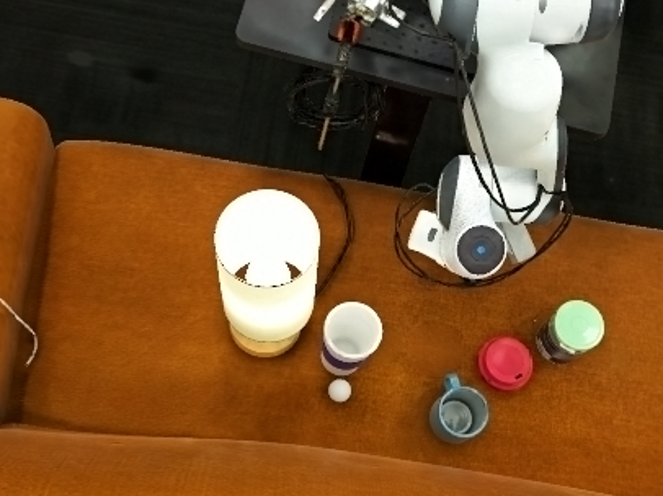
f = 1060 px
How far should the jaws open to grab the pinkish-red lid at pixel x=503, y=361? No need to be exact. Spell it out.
nine centimetres
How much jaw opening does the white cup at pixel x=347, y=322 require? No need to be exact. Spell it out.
nine centimetres
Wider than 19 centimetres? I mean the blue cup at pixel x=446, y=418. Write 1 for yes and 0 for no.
0
